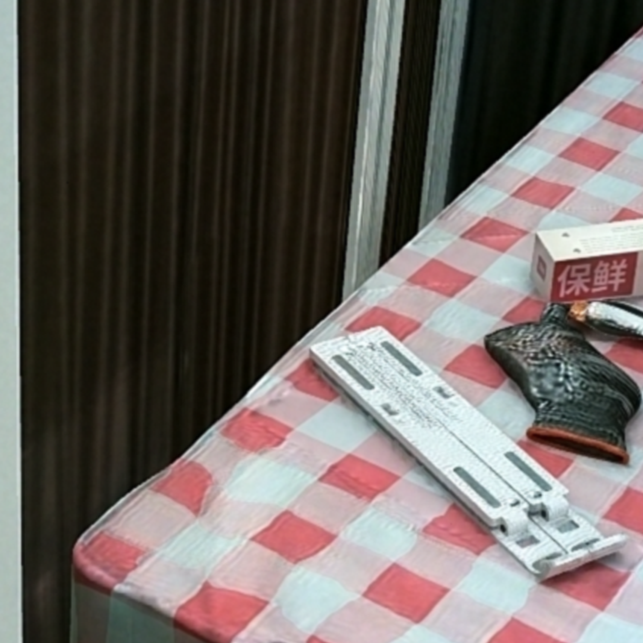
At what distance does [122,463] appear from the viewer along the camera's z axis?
63.95 inches

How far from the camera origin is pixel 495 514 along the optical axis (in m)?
1.351

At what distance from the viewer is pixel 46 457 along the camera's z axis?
153.5cm

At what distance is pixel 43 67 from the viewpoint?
137.5 cm

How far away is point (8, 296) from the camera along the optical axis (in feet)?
2.551

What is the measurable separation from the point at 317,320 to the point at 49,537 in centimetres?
34.9

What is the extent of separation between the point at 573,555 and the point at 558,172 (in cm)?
50.9

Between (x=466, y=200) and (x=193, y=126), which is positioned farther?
(x=466, y=200)

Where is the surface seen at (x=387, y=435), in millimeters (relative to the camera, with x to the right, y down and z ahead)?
(43, 74, 1431)

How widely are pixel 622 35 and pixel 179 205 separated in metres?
0.818

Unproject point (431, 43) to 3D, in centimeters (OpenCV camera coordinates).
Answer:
(11.3, -28.5, 225.0)

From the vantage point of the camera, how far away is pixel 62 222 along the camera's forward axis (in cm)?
145.2

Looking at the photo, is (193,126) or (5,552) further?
(193,126)

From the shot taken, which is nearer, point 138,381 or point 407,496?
point 407,496

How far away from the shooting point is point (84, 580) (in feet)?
4.275

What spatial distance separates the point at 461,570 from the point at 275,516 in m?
0.120

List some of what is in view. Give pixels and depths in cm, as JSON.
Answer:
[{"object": "silver folding laptop stand", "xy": [517, 513], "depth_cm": 135.3}]

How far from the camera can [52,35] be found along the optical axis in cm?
137.1
